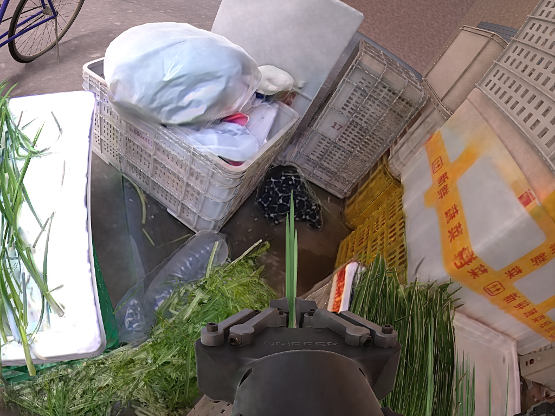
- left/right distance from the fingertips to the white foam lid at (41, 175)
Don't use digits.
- left three hundred fifty-nine millimetres
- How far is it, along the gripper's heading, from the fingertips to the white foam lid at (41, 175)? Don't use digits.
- sixty-four millimetres
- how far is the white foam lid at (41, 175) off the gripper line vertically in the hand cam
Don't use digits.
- up one hundred twenty-eight millimetres
